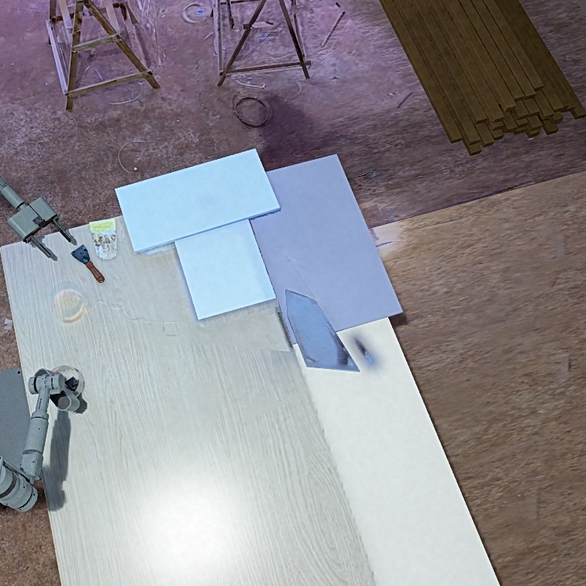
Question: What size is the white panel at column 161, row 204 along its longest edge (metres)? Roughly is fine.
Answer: 0.6 m

